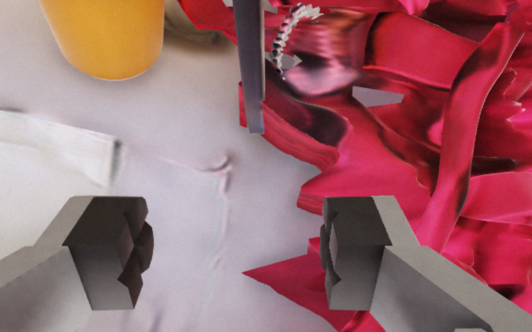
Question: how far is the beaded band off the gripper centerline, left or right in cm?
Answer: right by 2.5

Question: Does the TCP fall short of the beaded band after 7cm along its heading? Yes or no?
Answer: Yes

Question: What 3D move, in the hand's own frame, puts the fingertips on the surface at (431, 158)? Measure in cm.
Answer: right by 8.3, then down by 3.2, then forward by 8.1

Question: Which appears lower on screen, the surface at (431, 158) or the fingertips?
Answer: The fingertips

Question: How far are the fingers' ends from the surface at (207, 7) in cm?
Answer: 17.9

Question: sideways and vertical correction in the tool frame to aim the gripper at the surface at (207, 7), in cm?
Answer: left by 2.9, then up by 1.8

